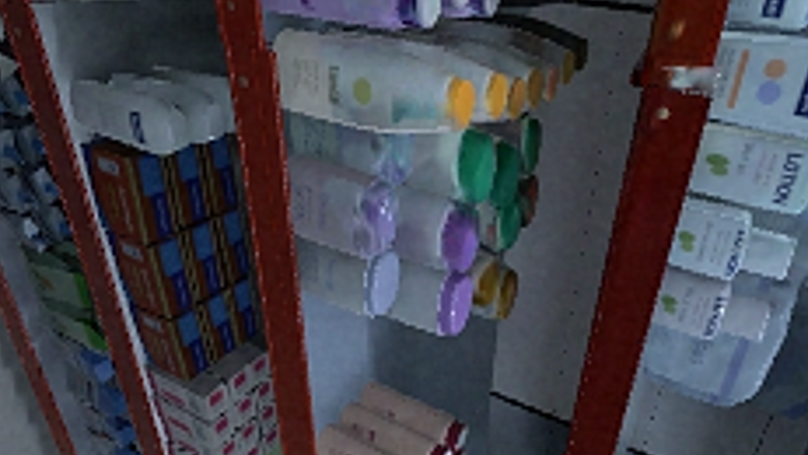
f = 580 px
The lavender toiletry bottle @ (337, 222) measures 3.9 inches across.
